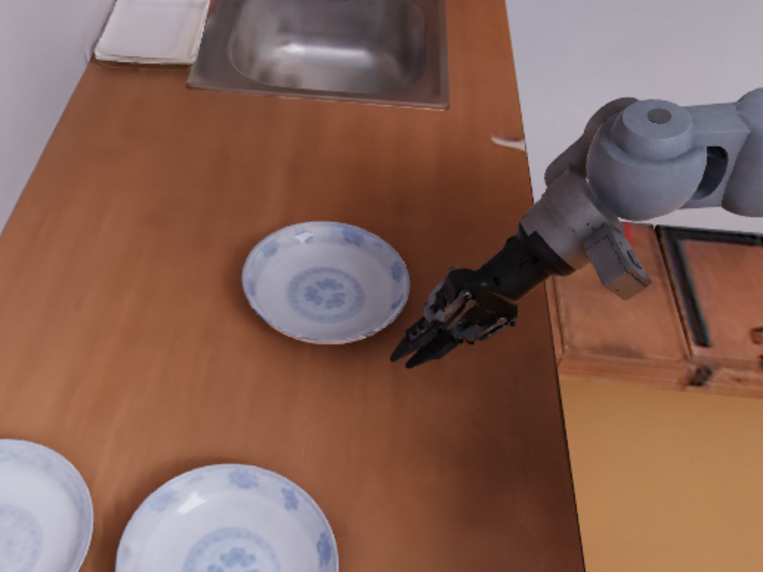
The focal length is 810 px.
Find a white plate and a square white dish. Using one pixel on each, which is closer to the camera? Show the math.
White plate: at (346, 286), depth ≈ 101.2 cm
Square white dish: at (163, 14), depth ≈ 144.3 cm
Compare the depths: 101.2 < 144.3
Answer: white plate
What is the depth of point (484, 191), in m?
1.153
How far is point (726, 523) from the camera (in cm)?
176.9
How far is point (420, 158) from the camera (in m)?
1.200
